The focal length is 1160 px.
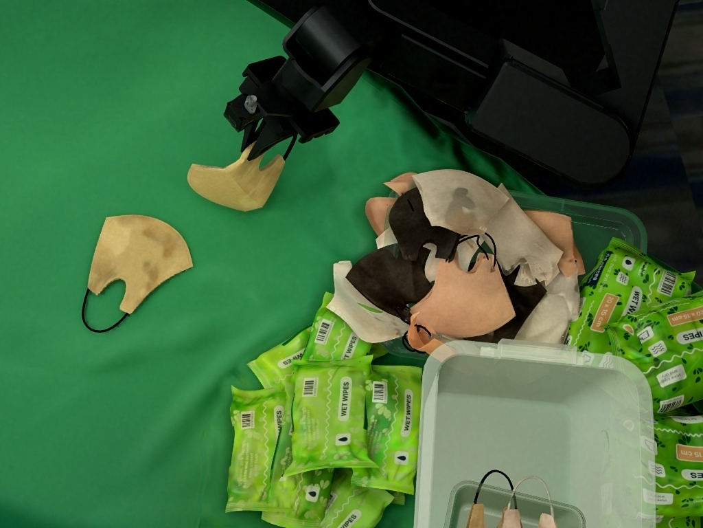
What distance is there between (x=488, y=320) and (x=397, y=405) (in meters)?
0.152

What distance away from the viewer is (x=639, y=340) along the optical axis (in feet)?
4.211

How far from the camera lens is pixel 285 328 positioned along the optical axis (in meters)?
1.375

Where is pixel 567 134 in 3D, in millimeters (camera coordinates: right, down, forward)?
(223, -133, 1200)

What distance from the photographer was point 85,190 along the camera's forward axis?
1.401 meters

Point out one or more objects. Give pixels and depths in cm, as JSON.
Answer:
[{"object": "tan mask", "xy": [129, 253], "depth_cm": 137.6}, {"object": "white mask", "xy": [521, 232], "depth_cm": 141.1}, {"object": "peach mask", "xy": [485, 307], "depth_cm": 135.1}, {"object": "small wipes pack", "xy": [252, 466], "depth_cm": 129.5}]

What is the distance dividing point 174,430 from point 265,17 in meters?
0.538

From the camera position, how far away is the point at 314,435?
126.8 centimetres

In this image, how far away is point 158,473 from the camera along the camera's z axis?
4.309ft

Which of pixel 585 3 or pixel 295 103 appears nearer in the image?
pixel 295 103

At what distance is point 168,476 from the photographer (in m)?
1.313

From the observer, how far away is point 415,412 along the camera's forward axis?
129.4 centimetres

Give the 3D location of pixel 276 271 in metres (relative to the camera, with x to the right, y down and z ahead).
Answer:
(-0.090, 0.009, 1.394)

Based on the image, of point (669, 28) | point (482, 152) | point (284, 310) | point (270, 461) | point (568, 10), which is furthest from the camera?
point (568, 10)

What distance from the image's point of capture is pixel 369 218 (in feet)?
4.581

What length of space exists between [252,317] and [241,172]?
6.99 inches

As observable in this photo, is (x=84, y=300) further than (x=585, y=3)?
No

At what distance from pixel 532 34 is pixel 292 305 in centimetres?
92.2
